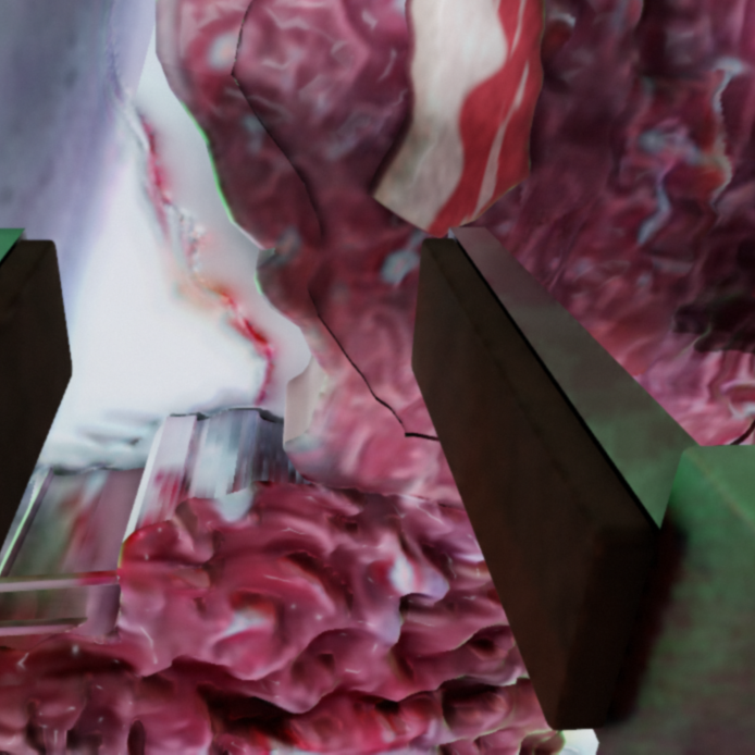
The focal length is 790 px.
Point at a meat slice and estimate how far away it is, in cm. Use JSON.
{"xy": [437, 190], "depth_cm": 13.2}
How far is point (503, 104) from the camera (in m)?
0.13
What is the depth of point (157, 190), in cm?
17.6
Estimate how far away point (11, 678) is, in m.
0.16
